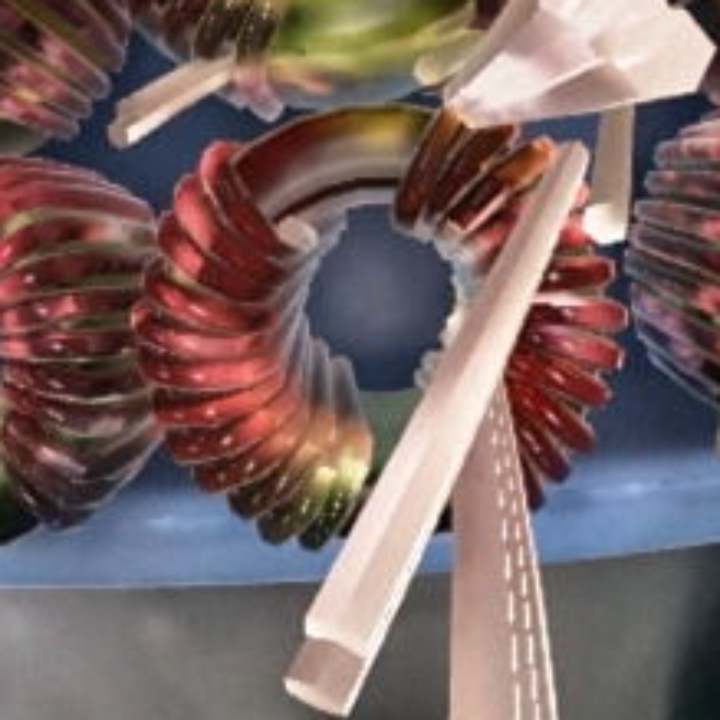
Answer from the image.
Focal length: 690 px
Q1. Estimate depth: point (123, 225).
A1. ~7.0cm

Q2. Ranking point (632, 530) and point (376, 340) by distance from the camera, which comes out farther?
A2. point (376, 340)

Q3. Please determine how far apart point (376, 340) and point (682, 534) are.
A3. ~4.7cm

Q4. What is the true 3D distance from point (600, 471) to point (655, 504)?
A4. ~0.7cm

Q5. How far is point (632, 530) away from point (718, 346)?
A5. ~2.2cm

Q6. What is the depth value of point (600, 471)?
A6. ~7.1cm

